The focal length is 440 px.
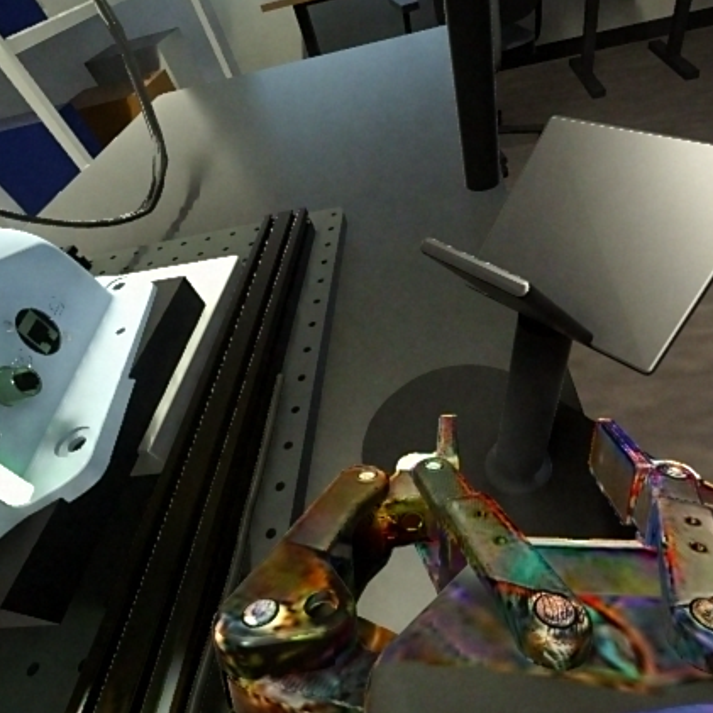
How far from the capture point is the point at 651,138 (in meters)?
0.14

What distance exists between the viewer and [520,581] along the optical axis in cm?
6.8

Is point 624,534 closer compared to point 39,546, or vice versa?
point 624,534

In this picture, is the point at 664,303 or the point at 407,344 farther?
the point at 407,344

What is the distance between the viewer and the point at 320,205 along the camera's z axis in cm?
47.9

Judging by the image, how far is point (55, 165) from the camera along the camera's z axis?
1.46 metres

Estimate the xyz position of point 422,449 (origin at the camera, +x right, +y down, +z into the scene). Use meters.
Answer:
(0.039, 0.051, 0.233)

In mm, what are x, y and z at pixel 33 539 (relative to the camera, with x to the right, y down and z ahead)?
(-127, 75, 197)

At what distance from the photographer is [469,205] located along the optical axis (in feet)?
1.31

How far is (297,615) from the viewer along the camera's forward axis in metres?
0.07

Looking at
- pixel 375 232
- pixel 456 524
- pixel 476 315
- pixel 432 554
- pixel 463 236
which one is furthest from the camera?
pixel 375 232

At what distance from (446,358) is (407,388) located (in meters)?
0.04

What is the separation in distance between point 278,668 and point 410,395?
0.20 m

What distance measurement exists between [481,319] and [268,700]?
10.22 inches

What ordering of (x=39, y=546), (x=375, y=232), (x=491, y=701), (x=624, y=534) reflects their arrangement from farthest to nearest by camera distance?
(x=375, y=232)
(x=39, y=546)
(x=624, y=534)
(x=491, y=701)

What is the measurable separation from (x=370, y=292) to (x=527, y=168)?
0.626 feet

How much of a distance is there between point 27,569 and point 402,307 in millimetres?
246

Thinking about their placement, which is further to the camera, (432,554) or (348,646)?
(432,554)

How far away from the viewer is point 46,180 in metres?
1.49

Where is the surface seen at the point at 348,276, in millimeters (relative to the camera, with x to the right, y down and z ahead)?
(0, -65, 375)

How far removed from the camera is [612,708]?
0.05 m

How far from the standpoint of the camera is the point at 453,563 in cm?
9.3

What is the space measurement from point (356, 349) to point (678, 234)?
8.33 inches
